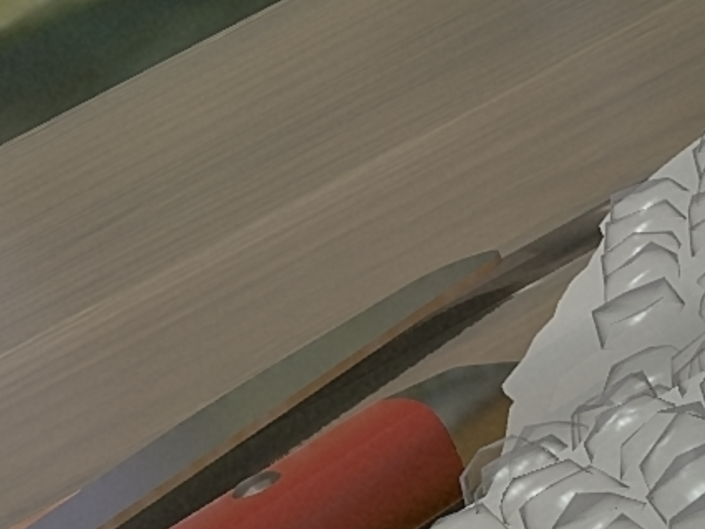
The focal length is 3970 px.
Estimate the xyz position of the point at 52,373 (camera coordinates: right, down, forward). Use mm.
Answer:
(-39, 14, 508)

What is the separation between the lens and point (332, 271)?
1.617ft

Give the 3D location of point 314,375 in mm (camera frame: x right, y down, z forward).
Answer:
(-4, 12, 425)

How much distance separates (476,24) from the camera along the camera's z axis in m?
0.612

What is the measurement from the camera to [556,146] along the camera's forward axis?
1.653 feet

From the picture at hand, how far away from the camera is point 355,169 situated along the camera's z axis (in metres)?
0.546

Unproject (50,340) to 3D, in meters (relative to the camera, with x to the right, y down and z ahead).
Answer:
(-0.040, 0.010, 0.528)

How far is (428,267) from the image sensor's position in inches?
18.58

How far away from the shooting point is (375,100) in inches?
23.19

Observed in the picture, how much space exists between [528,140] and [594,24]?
0.059m

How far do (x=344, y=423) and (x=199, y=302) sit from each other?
0.136 meters

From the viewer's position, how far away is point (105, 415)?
0.473m

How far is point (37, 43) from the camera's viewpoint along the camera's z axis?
71.3 centimetres

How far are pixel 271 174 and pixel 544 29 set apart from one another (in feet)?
0.155

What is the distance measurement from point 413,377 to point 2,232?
20.6 centimetres

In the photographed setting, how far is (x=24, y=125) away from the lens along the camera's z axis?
2.346ft

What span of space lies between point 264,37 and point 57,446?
0.762ft

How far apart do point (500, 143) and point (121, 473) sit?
0.115 metres
